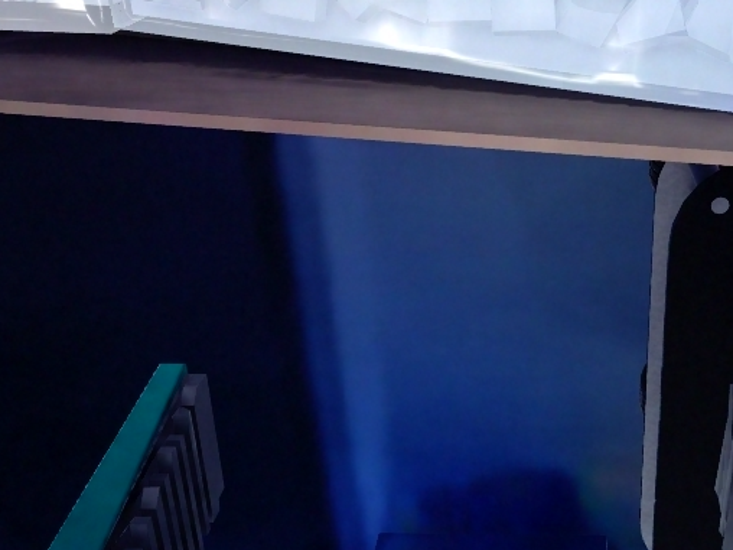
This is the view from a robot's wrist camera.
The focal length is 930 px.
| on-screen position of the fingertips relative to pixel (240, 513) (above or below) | above |
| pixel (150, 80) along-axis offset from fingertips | 31.4 cm |
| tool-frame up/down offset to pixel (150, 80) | 4.0 cm down |
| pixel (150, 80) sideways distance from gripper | 14.7 cm to the left |
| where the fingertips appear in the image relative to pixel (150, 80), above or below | below |
